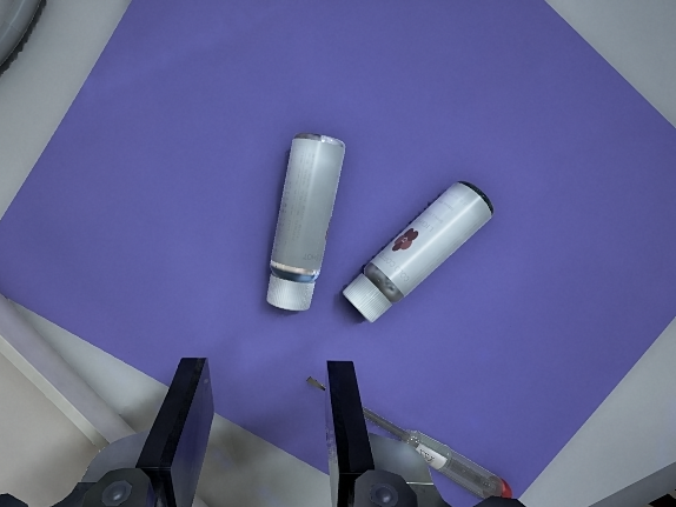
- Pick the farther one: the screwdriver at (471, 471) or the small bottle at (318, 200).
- Farther: the screwdriver
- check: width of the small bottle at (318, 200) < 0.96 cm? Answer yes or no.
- no
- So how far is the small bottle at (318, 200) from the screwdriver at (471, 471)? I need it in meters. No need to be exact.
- ~0.17 m
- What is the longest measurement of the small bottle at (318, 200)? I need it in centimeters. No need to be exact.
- It measures roughly 8 cm.
